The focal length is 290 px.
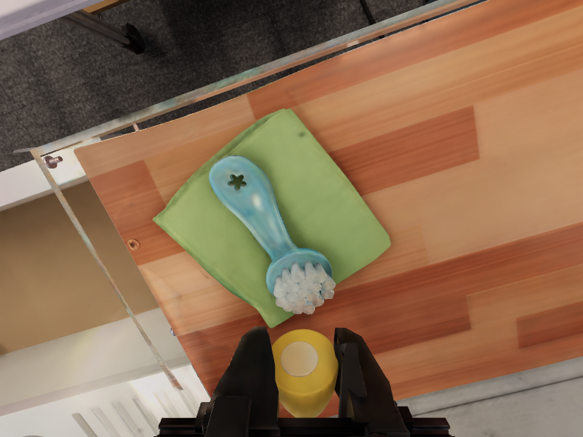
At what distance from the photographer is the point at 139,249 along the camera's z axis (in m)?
0.185

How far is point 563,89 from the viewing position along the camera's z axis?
0.513ft

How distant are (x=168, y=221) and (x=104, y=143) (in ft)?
0.181

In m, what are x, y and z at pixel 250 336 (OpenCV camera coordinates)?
(-0.017, 0.050, 0.124)

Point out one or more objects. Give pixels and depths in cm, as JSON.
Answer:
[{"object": "light blue brush", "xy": [297, 279], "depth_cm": 15.7}]

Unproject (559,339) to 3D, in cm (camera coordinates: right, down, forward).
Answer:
(19.0, 8.6, 20.9)

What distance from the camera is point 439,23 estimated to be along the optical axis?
0.480 feet

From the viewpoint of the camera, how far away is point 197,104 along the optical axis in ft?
2.121

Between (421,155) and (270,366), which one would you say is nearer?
(270,366)

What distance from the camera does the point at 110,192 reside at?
173 millimetres

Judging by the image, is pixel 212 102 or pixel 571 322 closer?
pixel 571 322

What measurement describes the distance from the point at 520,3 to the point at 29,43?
2.757 ft

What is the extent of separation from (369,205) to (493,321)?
0.411 ft

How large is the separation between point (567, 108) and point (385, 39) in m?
0.108

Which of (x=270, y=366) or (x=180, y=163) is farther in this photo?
(x=180, y=163)

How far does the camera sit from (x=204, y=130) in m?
0.162

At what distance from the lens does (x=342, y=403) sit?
0.358ft

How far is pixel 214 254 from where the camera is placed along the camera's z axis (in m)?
0.181
